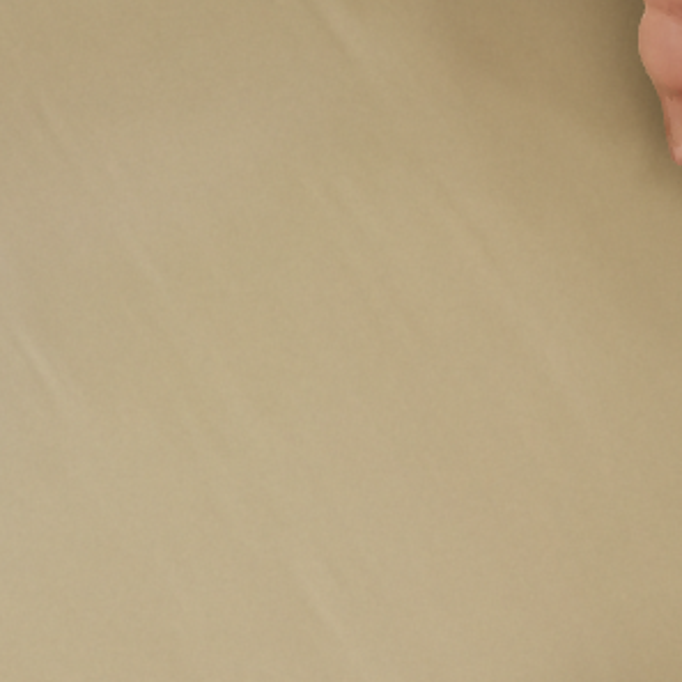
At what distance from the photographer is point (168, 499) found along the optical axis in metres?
0.268

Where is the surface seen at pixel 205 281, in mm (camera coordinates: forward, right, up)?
(274, -28, 12)

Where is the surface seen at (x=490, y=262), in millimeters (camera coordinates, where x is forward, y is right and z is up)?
(275, 31, 16)

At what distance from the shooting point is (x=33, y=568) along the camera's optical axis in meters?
0.266

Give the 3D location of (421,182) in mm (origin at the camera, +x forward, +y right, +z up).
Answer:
(277, 17, 33)

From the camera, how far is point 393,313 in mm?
274

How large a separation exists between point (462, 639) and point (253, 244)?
0.305ft

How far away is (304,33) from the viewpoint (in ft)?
0.922

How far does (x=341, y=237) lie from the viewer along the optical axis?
27.5 centimetres

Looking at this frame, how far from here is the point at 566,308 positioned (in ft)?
0.899

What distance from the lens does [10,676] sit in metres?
0.263

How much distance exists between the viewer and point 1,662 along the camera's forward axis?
264 millimetres

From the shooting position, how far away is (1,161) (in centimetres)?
27.7
